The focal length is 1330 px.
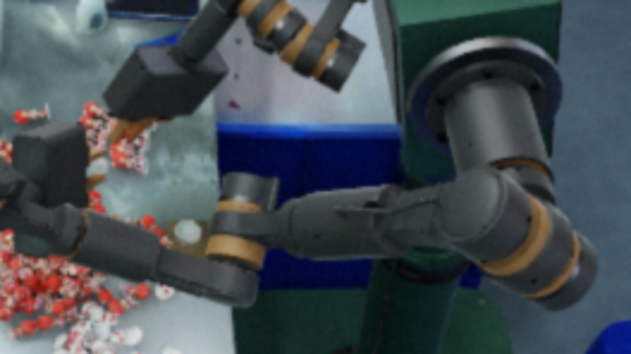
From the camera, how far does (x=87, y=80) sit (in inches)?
77.83

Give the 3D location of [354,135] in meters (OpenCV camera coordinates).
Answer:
(0.065, -0.069, 2.214)

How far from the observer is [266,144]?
2.23m

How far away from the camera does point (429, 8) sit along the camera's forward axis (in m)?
1.43

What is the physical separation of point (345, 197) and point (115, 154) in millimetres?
575

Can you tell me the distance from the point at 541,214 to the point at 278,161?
1028mm

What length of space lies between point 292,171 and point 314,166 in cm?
3.8

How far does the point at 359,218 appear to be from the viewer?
1.35m

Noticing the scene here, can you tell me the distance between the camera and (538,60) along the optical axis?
141.5 cm

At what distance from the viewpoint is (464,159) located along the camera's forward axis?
4.499 ft

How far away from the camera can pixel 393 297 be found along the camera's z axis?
6.362 feet

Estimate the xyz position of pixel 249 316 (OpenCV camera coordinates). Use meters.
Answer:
(-0.116, 0.246, 2.332)

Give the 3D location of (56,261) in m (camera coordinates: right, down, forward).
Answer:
(-0.332, 0.108, 1.691)

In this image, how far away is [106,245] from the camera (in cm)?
140.9

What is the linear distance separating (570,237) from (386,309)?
0.68 m

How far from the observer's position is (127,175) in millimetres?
1853
